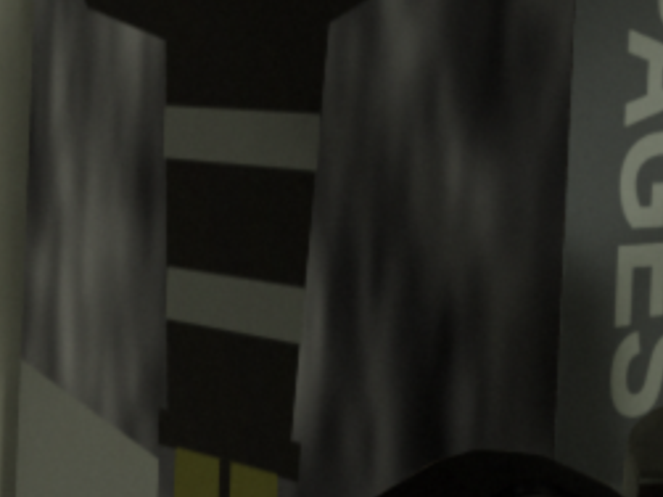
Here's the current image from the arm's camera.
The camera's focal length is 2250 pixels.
pixel (54, 96) distance to camera: 11.3 inches
pixel (51, 389) distance to camera: 11.4 inches
pixel (553, 70) distance to camera: 8.4 inches
pixel (257, 442) distance to camera: 10.0 inches
pixel (43, 85) distance to camera: 11.4 inches
